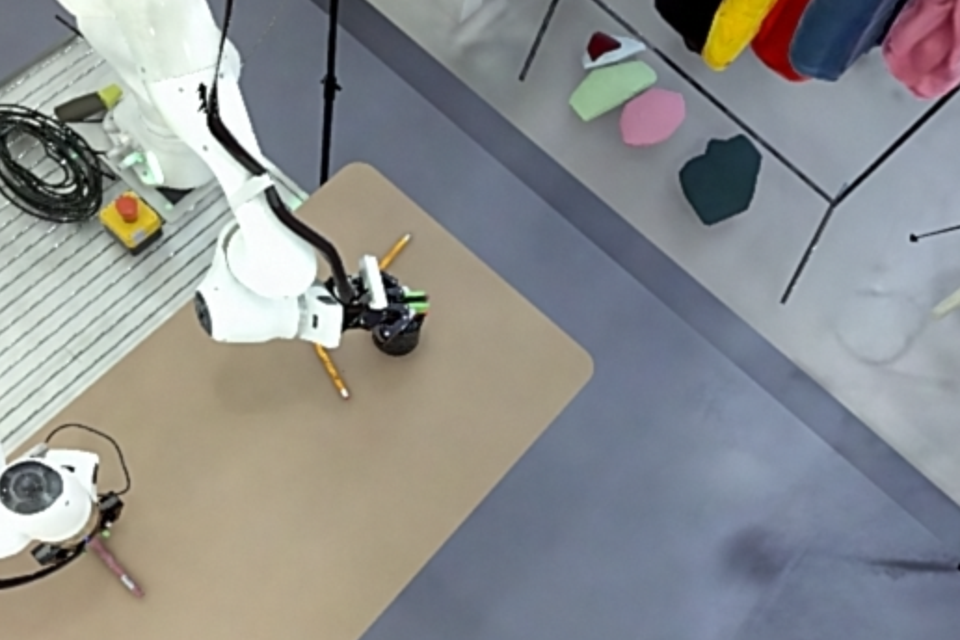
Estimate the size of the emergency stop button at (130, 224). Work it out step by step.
Real size: about 8.4 cm
Opposite edges: (115, 240), (148, 207)
Size in pixels = sqrt((148 - 115)^2 + (240 - 207)^2) = 47 px
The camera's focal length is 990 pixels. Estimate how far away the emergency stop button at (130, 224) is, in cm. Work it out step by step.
Distance from the camera = focal length * real size / size in pixels = 990 * 8.4 / 47 = 176.9 cm
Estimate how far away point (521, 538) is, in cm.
260.6
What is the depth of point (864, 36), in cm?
211.8
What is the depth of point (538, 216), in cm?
291.8
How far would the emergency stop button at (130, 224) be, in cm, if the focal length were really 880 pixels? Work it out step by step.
Distance from the camera = focal length * real size / size in pixels = 880 * 8.4 / 47 = 157.3 cm
